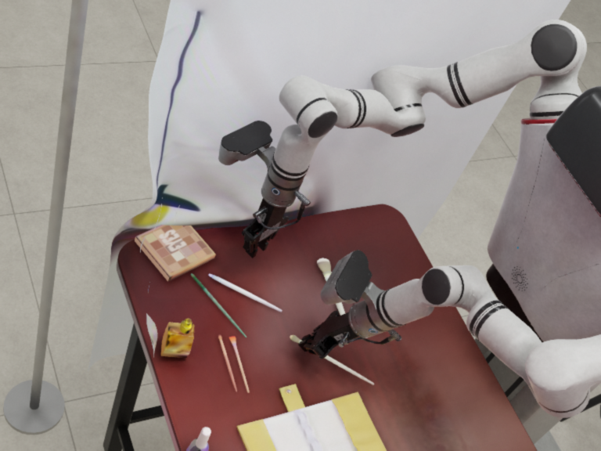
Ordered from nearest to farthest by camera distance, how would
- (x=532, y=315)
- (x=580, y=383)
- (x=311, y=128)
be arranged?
(x=580, y=383)
(x=311, y=128)
(x=532, y=315)

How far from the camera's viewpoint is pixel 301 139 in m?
1.26

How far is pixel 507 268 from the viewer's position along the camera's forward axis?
1358 millimetres

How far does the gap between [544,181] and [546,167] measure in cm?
2.1

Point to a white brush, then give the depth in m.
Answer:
(260, 300), 1.525 m

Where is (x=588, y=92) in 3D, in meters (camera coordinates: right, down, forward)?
(0.379, -0.175, 1.135)

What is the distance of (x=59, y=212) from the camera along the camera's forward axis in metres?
1.52

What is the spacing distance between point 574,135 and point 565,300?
258 mm

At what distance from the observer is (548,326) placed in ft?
4.30

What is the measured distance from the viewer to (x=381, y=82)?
1.38 metres

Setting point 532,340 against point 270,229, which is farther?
point 270,229

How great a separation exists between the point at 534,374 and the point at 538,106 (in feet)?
1.45

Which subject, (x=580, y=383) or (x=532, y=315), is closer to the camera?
(x=580, y=383)

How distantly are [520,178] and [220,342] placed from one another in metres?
0.56

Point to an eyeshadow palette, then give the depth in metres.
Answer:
[167,244], 1.534 metres

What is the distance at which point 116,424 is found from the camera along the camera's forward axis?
191.9 cm

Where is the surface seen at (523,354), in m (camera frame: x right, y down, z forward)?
(0.288, 0.166, 1.113)

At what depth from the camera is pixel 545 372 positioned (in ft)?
3.40

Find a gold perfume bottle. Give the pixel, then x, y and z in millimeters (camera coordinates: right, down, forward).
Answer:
(181, 342), at (-188, 185, 1369)

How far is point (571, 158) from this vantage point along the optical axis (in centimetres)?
113.4
